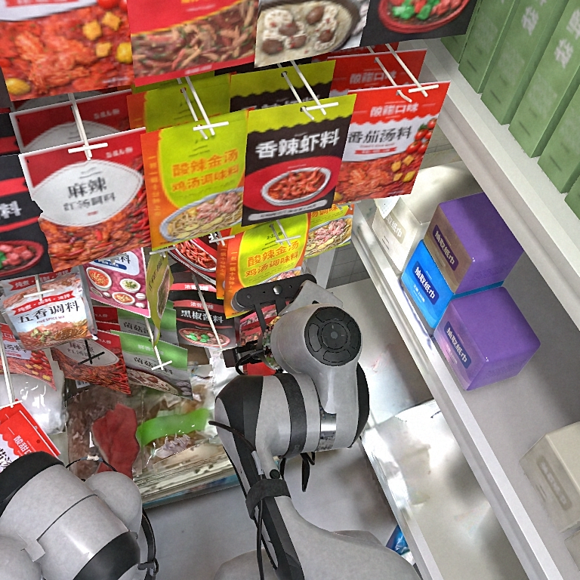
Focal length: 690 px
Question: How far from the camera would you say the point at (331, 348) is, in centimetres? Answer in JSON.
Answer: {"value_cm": 78.1}

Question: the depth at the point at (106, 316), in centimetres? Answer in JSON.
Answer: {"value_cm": 136.9}

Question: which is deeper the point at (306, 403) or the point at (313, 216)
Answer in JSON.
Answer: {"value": "point at (313, 216)"}

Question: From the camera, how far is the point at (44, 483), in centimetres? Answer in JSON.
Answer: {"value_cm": 86.1}

